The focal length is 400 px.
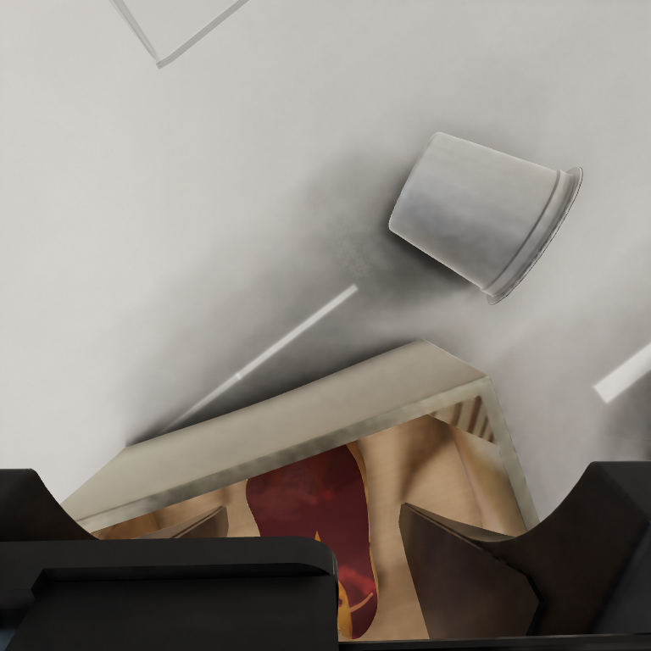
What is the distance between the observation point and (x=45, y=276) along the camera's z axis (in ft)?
0.52

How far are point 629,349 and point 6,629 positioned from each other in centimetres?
20.6

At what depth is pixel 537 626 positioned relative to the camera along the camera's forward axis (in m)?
0.07

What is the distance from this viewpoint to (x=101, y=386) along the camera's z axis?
163 mm

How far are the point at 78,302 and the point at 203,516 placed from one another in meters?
0.10

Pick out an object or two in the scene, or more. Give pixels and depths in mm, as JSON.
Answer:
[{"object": "small white container", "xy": [453, 206], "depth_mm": 123}, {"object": "clear holder", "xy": [184, 15], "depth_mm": 141}]

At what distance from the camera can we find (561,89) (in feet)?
0.52

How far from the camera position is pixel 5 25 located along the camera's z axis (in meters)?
0.15

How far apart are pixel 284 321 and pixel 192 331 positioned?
0.123 feet

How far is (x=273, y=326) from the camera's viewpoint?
0.534ft

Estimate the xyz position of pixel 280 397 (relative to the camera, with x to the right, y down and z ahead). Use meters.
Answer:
(-0.018, 0.029, 0.160)

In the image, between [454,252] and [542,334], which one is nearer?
[454,252]

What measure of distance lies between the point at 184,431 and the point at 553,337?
0.513 ft

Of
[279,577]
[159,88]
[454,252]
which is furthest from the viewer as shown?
[159,88]

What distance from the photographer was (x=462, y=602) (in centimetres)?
9.8

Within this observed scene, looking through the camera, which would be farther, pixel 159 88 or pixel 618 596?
pixel 159 88

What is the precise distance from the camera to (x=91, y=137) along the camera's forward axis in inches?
6.11

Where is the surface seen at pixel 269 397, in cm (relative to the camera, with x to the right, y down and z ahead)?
(-2.3, 3.0, 16.5)
